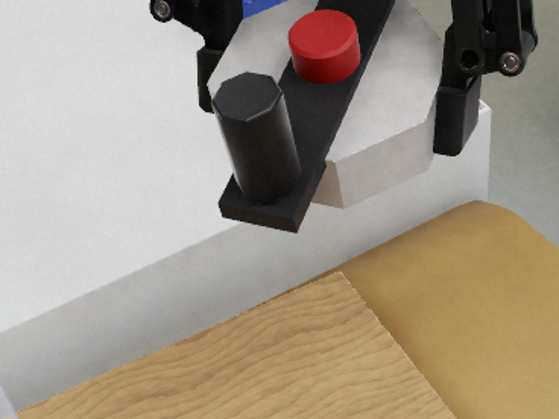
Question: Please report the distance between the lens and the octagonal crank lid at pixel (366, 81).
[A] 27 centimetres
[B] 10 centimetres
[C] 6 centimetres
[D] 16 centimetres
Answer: [A]

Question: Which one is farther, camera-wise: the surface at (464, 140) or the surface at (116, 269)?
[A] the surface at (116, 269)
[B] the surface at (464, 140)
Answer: [A]

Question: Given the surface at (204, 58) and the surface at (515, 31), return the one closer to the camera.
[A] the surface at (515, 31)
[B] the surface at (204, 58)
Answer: [A]

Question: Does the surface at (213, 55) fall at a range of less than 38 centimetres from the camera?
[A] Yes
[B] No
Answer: [A]

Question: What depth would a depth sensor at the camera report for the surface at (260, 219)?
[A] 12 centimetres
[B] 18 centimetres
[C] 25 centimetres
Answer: [C]

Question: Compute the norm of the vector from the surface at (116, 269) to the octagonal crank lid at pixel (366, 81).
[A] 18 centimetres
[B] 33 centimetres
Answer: [A]

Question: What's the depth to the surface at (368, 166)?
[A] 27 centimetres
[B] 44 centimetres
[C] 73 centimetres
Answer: [A]

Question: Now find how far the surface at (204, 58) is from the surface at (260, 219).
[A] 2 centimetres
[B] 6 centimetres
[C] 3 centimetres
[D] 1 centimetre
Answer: [B]

